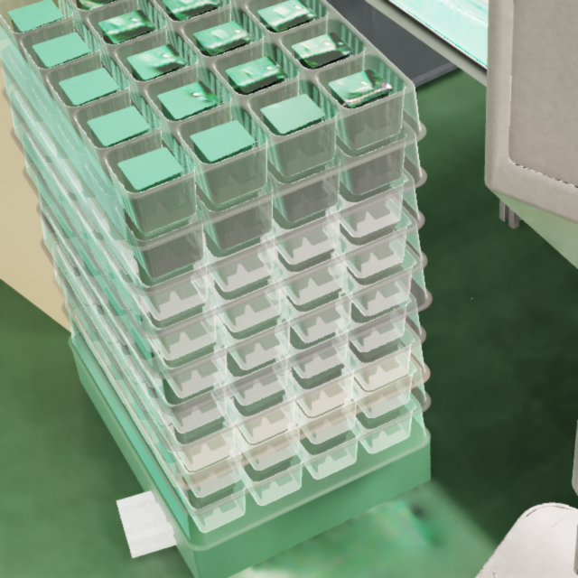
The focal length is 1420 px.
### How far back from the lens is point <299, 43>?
5.6 feet

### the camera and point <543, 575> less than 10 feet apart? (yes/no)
yes

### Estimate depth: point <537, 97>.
2.6 feet

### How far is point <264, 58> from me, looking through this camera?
5.6 feet

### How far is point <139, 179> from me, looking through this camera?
5.1 feet

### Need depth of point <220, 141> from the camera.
5.2 feet

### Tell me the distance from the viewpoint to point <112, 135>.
5.3 feet

